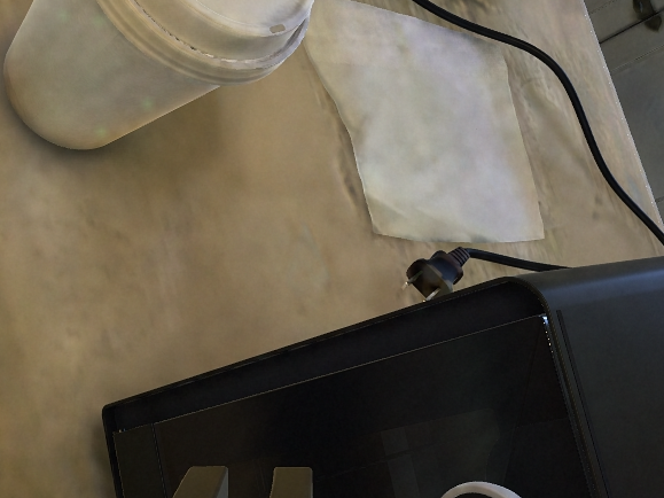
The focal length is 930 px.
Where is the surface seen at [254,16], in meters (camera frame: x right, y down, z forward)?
(-0.026, -0.076, 0.304)

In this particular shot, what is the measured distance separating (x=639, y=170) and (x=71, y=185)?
0.440 metres

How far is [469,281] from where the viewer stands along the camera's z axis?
20.63 inches

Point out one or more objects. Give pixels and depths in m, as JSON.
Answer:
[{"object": "white paper napkin", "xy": [393, 77], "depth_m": 0.530}]

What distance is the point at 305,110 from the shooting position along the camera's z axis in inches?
18.92

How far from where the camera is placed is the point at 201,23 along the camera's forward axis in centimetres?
29.0

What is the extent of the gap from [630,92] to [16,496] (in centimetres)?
149.1

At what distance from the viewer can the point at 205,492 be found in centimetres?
15.3

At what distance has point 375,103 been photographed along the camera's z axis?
0.515 m

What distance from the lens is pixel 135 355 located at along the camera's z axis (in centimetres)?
38.1

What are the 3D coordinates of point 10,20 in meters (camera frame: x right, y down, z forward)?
(-0.135, -0.096, 0.387)

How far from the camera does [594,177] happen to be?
0.635 m

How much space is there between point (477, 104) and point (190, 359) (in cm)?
26.8

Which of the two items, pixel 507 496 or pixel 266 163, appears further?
pixel 266 163

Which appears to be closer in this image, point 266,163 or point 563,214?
point 266,163

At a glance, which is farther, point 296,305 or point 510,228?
point 510,228

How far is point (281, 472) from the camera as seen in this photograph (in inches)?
6.57
